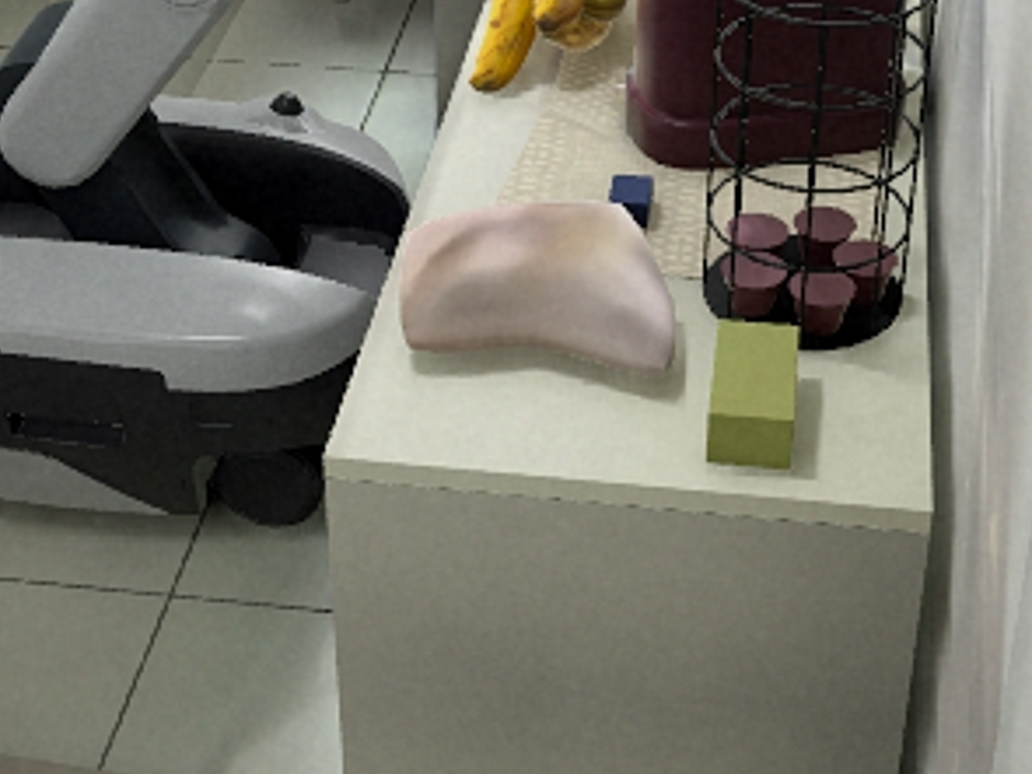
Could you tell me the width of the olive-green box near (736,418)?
Around 0.05 m, I'd say.
